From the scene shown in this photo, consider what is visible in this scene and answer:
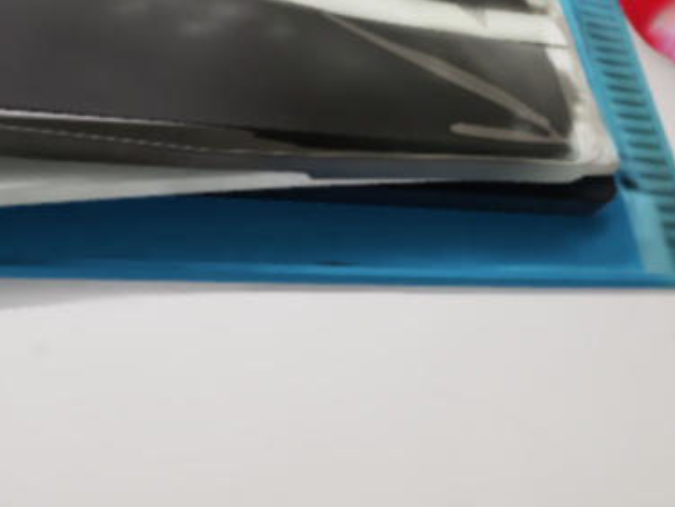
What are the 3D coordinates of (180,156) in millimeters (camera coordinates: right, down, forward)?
(-29, -19, 123)

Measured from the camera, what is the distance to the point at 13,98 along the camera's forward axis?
117 millimetres

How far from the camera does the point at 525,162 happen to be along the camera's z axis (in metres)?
0.133

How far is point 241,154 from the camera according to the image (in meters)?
0.124

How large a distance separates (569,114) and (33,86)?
0.116 m

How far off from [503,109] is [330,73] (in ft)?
0.141

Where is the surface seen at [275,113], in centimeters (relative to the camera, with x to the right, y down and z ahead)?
(-1.1, -3.0, 12.5)

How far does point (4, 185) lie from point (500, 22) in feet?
0.392

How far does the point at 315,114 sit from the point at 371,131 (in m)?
0.012

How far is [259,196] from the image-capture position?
0.467ft

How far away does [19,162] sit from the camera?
12.3 cm

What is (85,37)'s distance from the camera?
127 millimetres

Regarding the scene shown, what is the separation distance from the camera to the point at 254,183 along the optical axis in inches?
5.16

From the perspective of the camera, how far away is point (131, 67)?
0.410ft

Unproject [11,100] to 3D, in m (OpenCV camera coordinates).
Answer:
(-0.055, -0.027, 0.117)

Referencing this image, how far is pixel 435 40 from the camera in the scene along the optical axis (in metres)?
0.145

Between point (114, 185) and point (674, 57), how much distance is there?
199 mm

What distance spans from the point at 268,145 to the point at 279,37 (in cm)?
2.9
